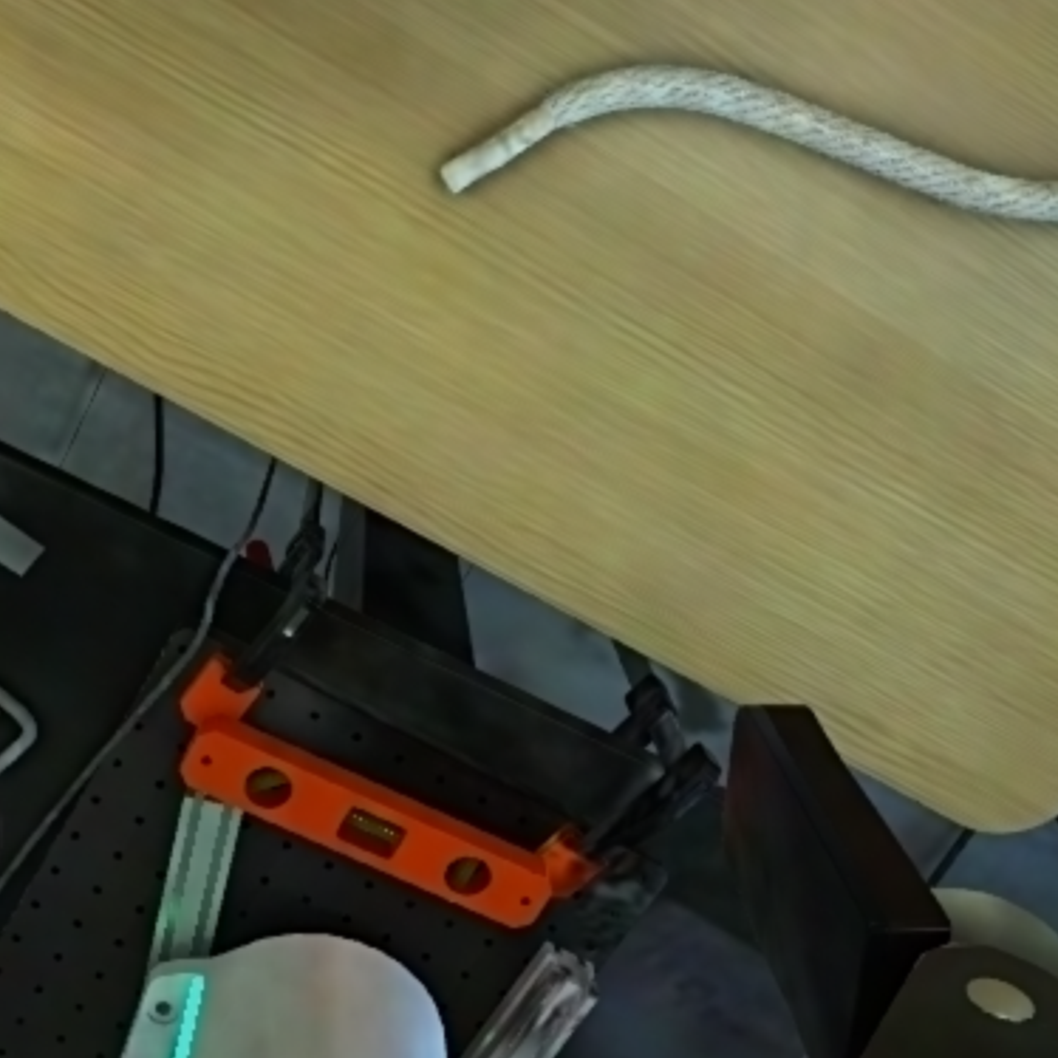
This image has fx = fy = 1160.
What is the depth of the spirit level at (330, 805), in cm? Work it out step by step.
Physical span ≈ 20.3 cm
Edges: (190, 743), (548, 902)
Span in pixels = sqrt((548 - 190)^2 + (902 - 743)^2) = 392 px
Distance = focal length * physical span / span in pixels = 1160 * 20.3 / 392 = 60.1 cm
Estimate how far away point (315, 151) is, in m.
0.55
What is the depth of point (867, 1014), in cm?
9.9
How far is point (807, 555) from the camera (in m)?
0.62
